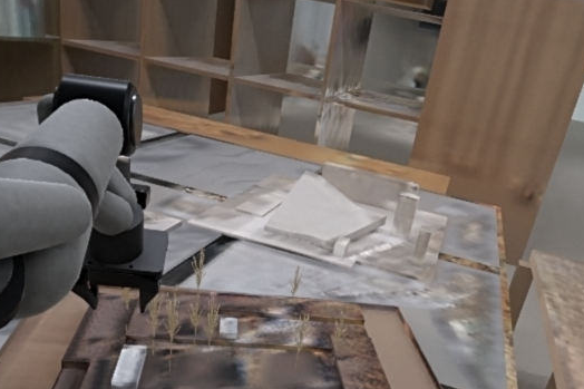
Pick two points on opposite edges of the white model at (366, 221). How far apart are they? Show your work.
Real size ≈ 58.2 cm
Edges: (240, 191), (442, 240)
Size in the image = √((442 − 240)² + (240 − 191)²) = 208 px
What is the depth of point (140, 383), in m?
0.669
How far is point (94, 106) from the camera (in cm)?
41.2
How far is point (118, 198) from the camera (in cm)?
51.7
